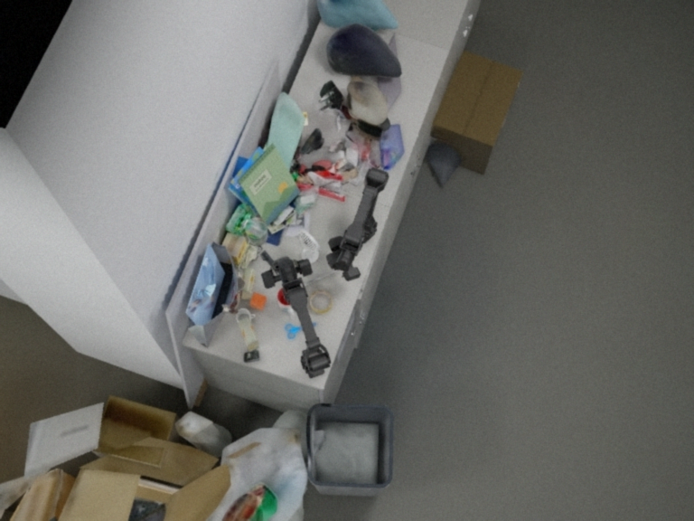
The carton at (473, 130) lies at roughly 4.85 metres from the camera.
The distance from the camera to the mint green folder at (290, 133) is 4.19 metres.
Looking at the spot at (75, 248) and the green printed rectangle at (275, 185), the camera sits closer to the spot at (75, 248).
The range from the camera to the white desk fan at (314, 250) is 3.95 metres.
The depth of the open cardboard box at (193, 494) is 4.10 metres.
